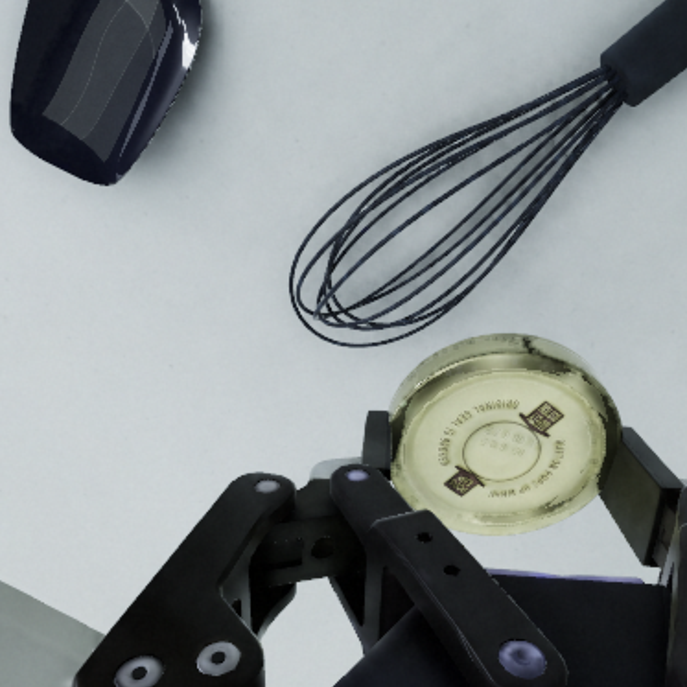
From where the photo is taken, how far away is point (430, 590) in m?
0.082

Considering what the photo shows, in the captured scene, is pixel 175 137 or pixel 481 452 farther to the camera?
pixel 175 137

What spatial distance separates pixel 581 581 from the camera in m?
0.093

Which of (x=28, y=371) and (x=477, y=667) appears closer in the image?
(x=477, y=667)

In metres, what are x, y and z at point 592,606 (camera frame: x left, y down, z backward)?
(-0.040, 0.043, -0.087)

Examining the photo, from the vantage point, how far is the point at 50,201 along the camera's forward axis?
26.1cm

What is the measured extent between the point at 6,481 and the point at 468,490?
297 mm

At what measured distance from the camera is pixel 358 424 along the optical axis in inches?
11.73

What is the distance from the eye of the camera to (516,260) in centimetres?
24.7

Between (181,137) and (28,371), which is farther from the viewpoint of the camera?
(28,371)

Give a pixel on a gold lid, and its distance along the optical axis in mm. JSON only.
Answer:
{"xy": [511, 444], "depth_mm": 153}

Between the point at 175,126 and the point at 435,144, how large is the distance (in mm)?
107

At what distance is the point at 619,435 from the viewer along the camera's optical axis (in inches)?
5.80

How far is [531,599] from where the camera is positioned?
8.9 cm

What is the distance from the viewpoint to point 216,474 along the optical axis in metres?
0.325

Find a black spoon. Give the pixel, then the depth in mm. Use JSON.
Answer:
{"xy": [89, 116], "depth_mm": 223}

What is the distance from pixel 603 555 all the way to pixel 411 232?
0.226 metres

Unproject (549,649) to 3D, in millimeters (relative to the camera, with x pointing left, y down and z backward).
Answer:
(-27, 40, -71)

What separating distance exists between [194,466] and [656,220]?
26.2cm
